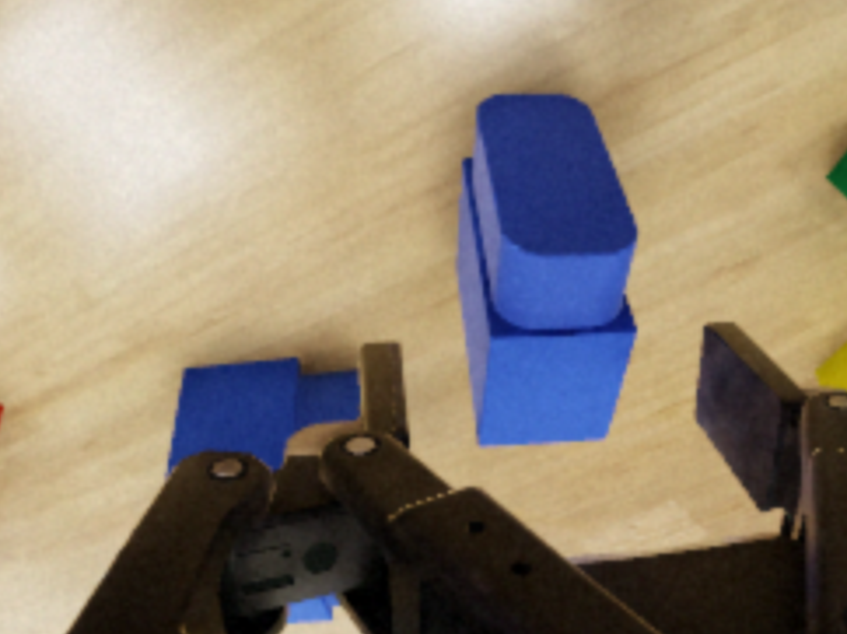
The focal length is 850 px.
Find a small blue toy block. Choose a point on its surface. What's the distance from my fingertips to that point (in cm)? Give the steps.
Where the fingertips would meet: at (552, 372), depth ≈ 16.8 cm
Small blue toy block: at (537, 383), depth ≈ 18.0 cm
Ahead = object depth - fingertip depth = 18.0 - 16.8 = 1.2 cm
Right of the fingertips ≈ -0.1 cm
Down from the fingertips ≈ 0.4 cm
Straight-line distance = sqrt(ahead^2 + right^2 + down^2) = sqrt(1.2^2 + (-0.1)^2 + 0.4^2) = 1.3 cm
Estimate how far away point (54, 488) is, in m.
0.312
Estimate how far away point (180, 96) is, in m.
0.202
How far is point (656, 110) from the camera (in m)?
0.212
